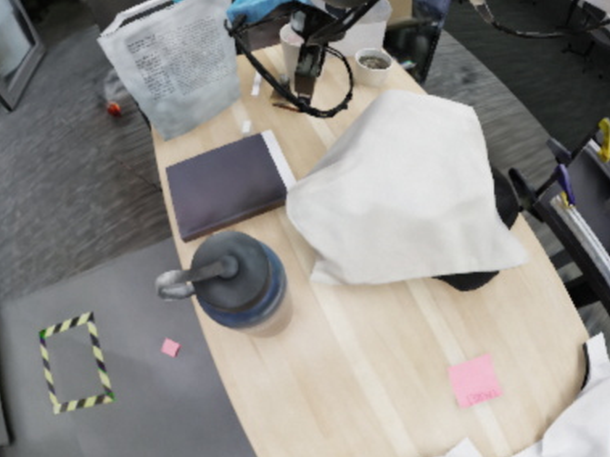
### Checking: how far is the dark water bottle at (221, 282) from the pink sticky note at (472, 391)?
roughly 399 millimetres

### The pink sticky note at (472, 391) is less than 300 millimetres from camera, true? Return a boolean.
false

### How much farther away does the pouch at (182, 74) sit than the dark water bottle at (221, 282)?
Just about 220 millimetres.

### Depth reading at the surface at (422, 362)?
It's about 413 millimetres away.

